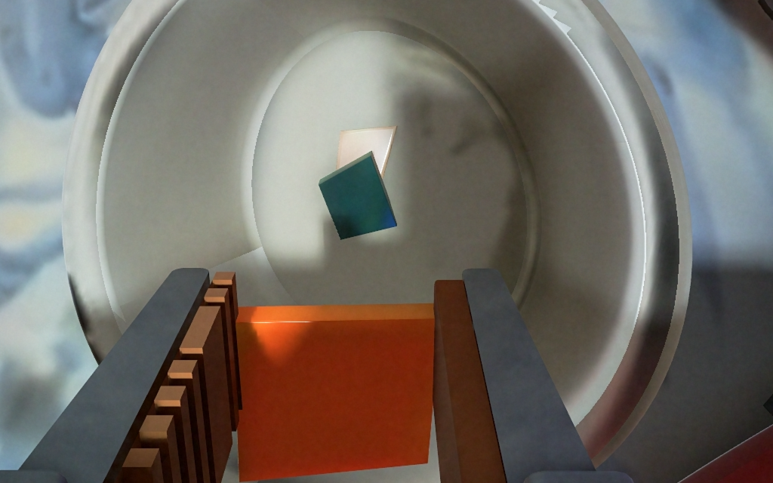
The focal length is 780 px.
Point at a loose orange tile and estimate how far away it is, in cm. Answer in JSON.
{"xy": [360, 378], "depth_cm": 8.6}
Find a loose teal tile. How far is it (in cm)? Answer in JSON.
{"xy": [364, 186], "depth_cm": 16.8}
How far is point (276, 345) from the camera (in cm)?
8.4
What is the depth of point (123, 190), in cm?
12.0
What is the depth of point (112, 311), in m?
0.115
